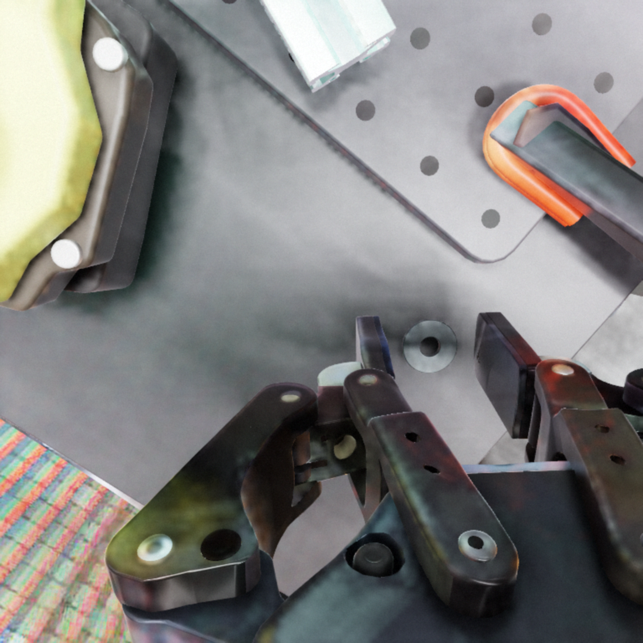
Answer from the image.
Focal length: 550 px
Pick the nearer of the washer at x=447, y=338 and the spot at x=538, y=436. Tell me briefly. Going with the spot at x=538, y=436.
Depth-wise, which is further back, the spot at x=59, y=470 or the spot at x=392, y=141? Tell me briefly. The spot at x=59, y=470 is further.
Which of these is closer to the viewer: the spot at x=104, y=38 or the spot at x=585, y=169? Tell me briefly. The spot at x=104, y=38 is in front.
